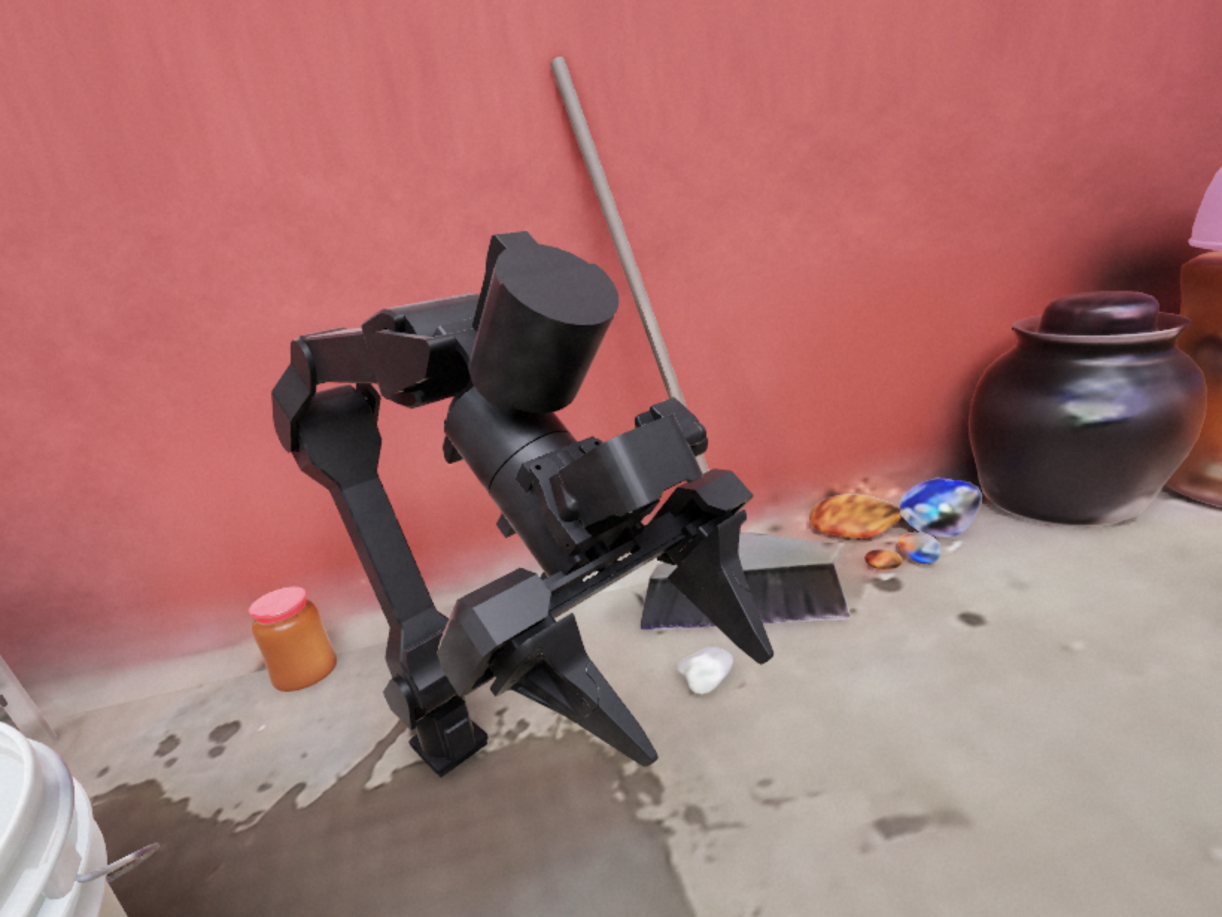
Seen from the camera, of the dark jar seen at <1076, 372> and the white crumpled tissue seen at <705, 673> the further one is the dark jar.
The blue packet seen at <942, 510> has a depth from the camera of 0.89 m.
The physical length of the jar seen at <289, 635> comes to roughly 0.13 m.
